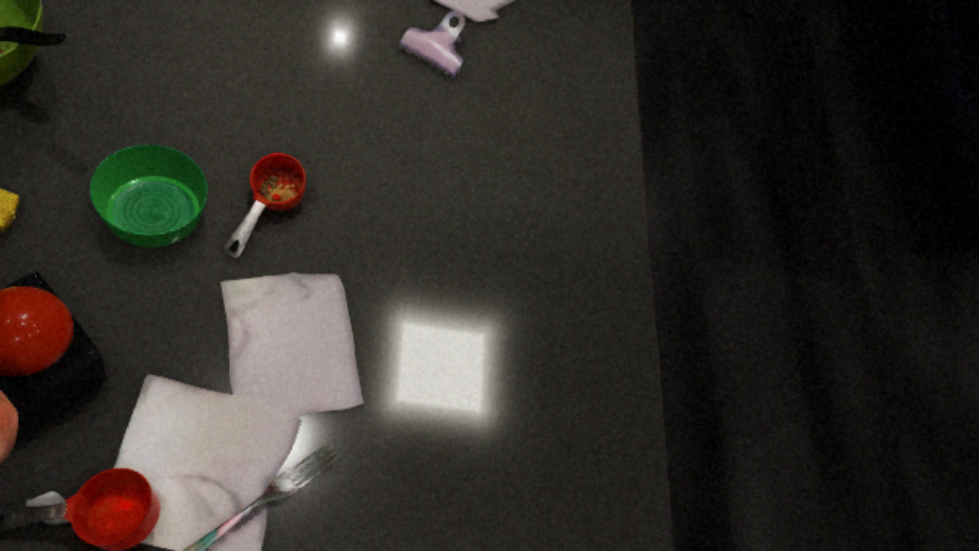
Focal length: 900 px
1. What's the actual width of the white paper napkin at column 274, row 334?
Around 13.2 centimeters
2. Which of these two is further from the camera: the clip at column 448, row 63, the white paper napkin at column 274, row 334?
The clip
